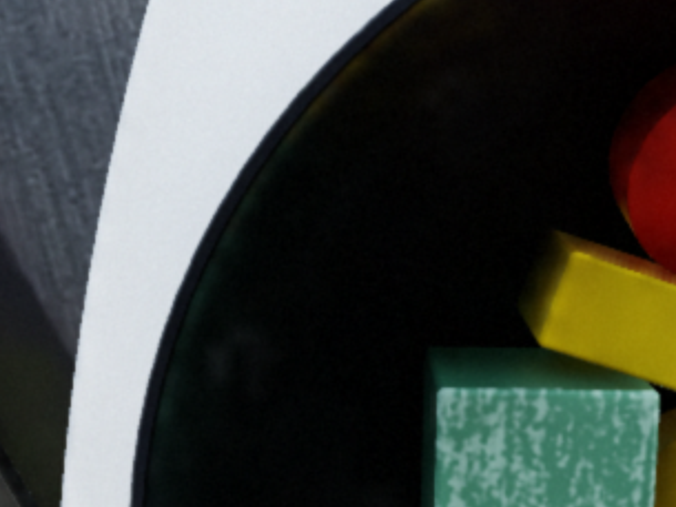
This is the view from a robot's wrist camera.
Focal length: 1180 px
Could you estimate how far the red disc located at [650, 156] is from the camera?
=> 17.6 cm.
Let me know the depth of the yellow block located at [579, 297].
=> 17.1 cm.
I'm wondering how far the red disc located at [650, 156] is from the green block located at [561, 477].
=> 5.0 cm.
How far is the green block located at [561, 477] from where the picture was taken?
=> 17.0 cm.
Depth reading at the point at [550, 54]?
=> 17.8 cm.
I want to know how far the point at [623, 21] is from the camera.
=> 17.6 cm.
